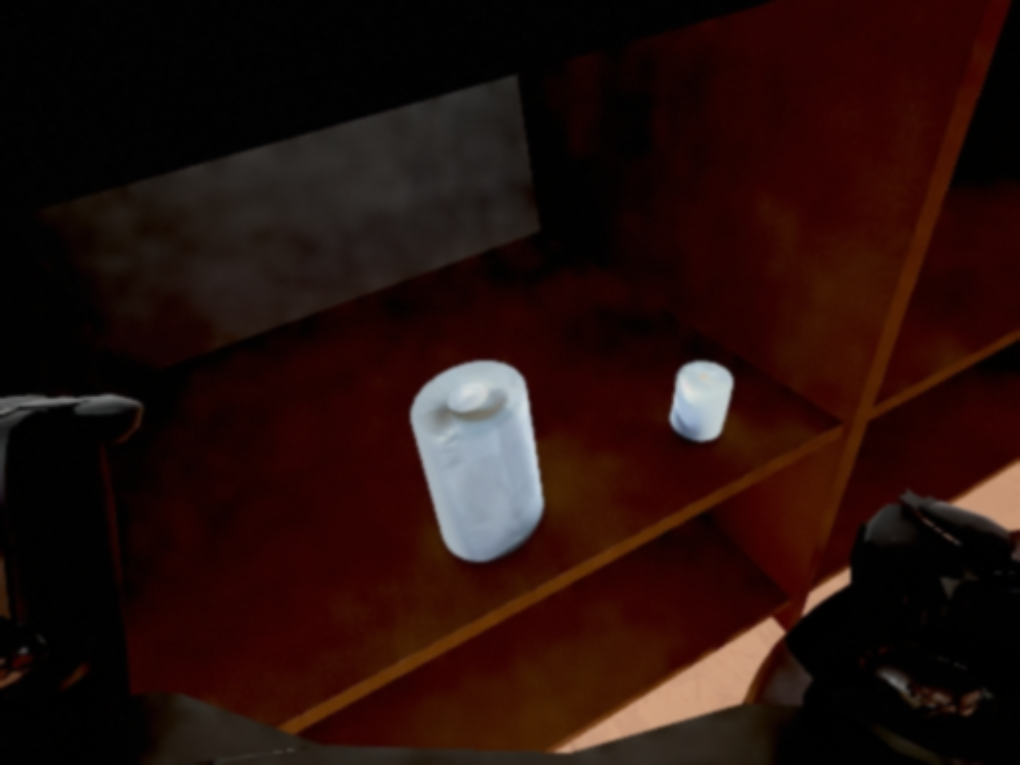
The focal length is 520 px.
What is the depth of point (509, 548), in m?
0.530
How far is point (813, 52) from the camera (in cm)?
45.6
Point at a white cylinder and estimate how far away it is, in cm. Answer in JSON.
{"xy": [692, 413], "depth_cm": 56.8}
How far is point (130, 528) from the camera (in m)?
0.662
